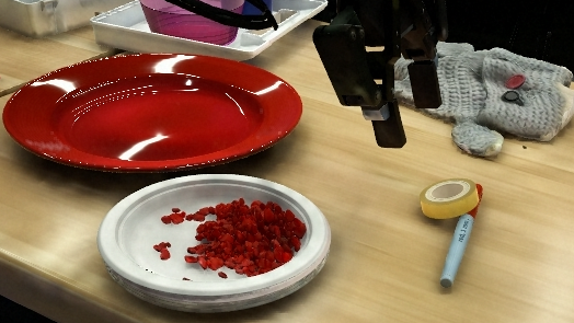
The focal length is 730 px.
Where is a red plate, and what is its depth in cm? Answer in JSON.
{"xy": [126, 104], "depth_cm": 71.0}
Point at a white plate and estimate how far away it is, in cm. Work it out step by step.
Location: (130, 243)
Endpoints: (97, 234), (326, 234)
Apparent size = 326 − 97 = 229 px
Physical size ≈ 15.2 cm
Distance from the camera = focal length × physical size ÷ apparent size = 730 × 15.2 ÷ 229 = 48.5 cm
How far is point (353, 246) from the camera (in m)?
0.543
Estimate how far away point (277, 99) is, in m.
0.707
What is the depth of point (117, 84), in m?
0.729
